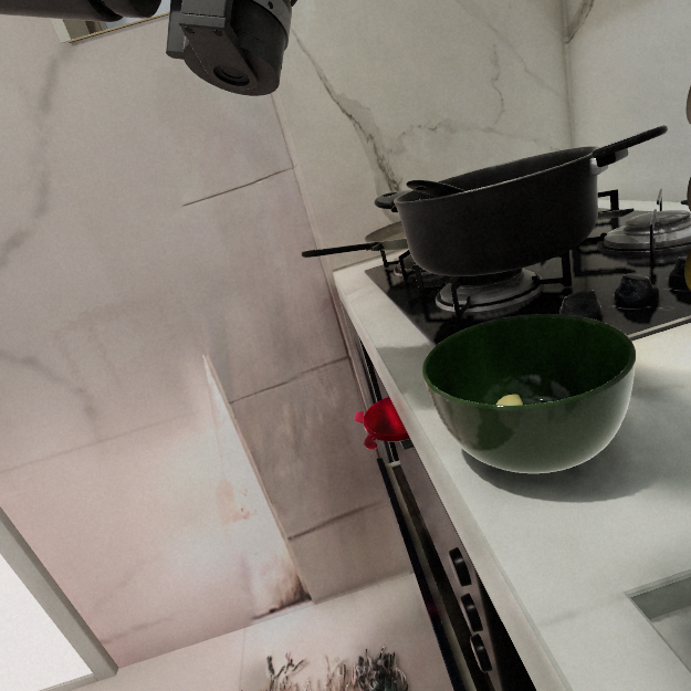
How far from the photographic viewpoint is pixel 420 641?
3.770 ft

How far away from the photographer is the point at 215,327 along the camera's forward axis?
0.992 metres

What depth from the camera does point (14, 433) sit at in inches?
40.09

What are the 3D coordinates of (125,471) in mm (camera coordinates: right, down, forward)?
(-556, 318, 1090)

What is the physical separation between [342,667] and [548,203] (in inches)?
48.88

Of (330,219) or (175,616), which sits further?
(175,616)

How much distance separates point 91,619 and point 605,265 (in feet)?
5.073

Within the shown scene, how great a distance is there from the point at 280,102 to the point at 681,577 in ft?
3.038

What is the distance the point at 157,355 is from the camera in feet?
3.271

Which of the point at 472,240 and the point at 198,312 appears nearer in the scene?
the point at 472,240

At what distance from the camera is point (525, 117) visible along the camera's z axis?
0.920m

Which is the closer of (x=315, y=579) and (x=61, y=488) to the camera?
(x=61, y=488)

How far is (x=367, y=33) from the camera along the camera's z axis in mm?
830

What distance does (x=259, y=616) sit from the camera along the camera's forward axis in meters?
1.318

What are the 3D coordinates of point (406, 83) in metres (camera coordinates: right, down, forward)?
(0.123, -0.532, 0.868)

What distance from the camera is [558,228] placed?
446mm

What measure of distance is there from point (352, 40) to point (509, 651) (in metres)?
1.008
